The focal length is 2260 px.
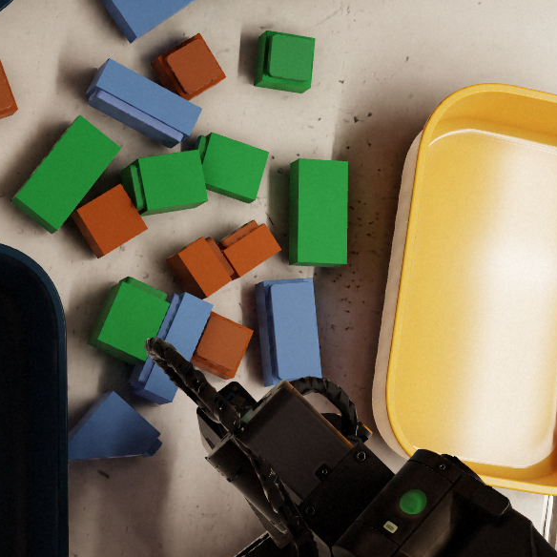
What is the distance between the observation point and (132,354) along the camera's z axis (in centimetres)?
133.8

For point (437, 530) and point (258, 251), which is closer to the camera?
point (437, 530)

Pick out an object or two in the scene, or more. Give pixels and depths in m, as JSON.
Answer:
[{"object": "long green toy brick", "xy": [319, 235], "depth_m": 1.387}]

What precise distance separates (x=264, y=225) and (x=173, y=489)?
0.555ft

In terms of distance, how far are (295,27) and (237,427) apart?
1.157 ft

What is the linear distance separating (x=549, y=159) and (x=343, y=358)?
0.19m

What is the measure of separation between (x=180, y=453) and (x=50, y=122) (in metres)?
0.21

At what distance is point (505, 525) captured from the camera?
3.579 ft

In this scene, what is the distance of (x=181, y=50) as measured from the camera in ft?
4.51

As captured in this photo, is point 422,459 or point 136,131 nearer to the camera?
point 422,459

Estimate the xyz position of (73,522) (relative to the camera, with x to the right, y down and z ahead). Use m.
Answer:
(-0.122, 0.145, 1.349)

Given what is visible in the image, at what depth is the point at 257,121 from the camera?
4.622ft

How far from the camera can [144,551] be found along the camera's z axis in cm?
135.9

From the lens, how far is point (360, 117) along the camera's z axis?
1428mm

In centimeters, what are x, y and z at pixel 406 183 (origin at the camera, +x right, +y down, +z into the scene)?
(7.9, -5.9, 140.3)

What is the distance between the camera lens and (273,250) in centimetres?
136.9

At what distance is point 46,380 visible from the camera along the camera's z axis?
4.296ft
